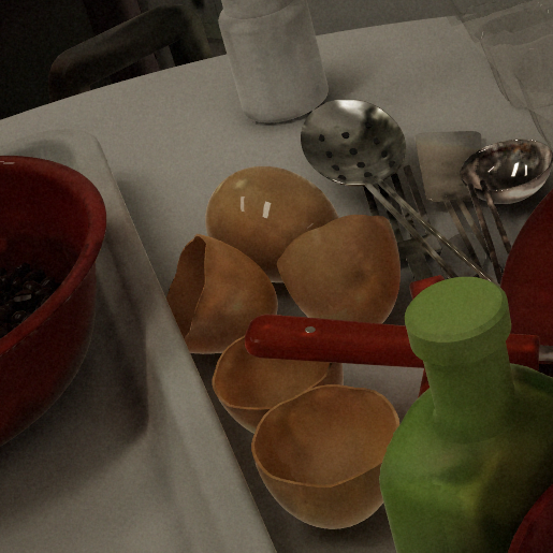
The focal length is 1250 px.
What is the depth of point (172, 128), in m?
0.64
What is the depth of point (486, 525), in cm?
26.3
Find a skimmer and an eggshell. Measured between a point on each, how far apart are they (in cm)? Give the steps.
Skimmer: at (369, 140), depth ≈ 54.6 cm
Eggshell: at (319, 262), depth ≈ 43.6 cm
Gap across the image ≈ 5.7 cm
Depth gap = 54.6 − 43.6 = 11.0 cm
Distance = √(gap across the image² + depth gap²) = √(5.7² + 11.0²) = 12.4 cm
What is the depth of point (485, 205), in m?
0.51
